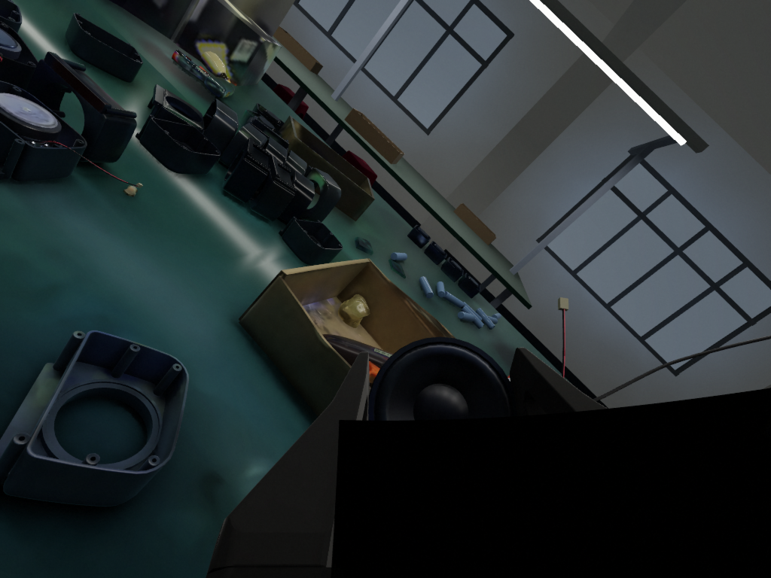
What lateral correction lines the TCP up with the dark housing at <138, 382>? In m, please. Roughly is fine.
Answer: Close to 0.18 m to the left.
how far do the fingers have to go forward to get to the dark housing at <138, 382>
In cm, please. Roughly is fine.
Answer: About 7 cm along the axis.
